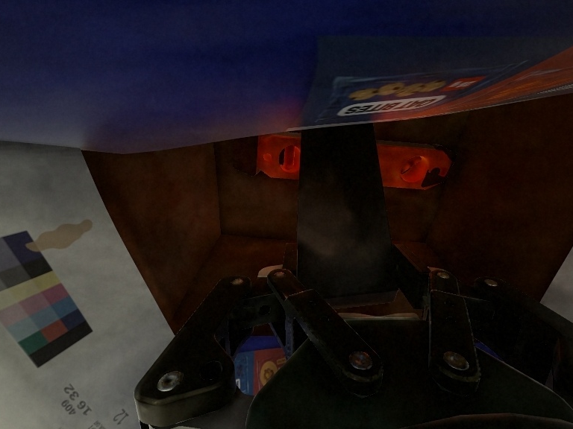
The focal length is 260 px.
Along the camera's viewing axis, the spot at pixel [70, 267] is 9.1 centimetres out.
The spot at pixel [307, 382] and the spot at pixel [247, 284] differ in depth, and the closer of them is the spot at pixel [307, 382].
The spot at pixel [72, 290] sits 9.1 centimetres from the camera.
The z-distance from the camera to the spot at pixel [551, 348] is 7.9 centimetres.
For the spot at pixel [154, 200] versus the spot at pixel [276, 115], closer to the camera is the spot at pixel [276, 115].
